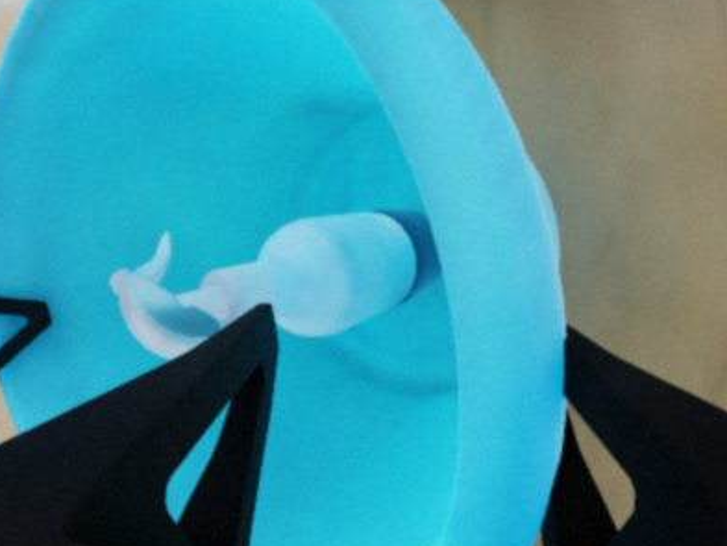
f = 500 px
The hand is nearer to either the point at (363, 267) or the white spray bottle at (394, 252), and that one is the point at (363, 267).
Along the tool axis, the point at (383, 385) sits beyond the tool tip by 19.8cm.
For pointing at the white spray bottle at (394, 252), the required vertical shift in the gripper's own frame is down.
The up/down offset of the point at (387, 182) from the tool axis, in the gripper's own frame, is 8.5cm down.
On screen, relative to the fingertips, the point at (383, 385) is lower.
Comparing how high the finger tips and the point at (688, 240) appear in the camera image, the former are lower.
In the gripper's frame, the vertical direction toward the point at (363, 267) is down.
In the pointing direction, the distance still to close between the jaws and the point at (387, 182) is 27.4cm.
